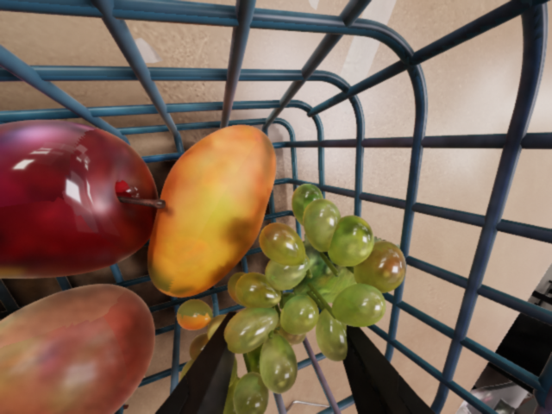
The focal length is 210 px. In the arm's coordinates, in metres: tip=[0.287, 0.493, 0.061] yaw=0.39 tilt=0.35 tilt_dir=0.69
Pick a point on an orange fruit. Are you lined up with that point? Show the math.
Orange fruit: pixel (201, 249)
Going straight down, the gripper lands at: (254, 252)
Gap right in the picture ≈ -0.040 m
Gap up in the picture ≈ 0.038 m
Picture right, in the arm's axes = (cos(yaw), sin(yaw)) = (cos(0.39), sin(0.39)) = (0.925, 0.380)
Picture up, in the arm's axes = (-sin(yaw), cos(yaw)) = (-0.380, 0.925)
Move = gap right × picture right + gap up × picture up = -0.040 × (0.925, 0.380) + 0.038 × (-0.380, 0.925) = (-0.051, 0.020) m
New position = tip + move = (0.287, 0.493) + (-0.051, 0.020) = (0.236, 0.513) m
Length of the move = √((-0.051)² + 0.020²) = 0.055 m
Lined up (within 0.02 m)? 0.055 ≥ 0.02, so no
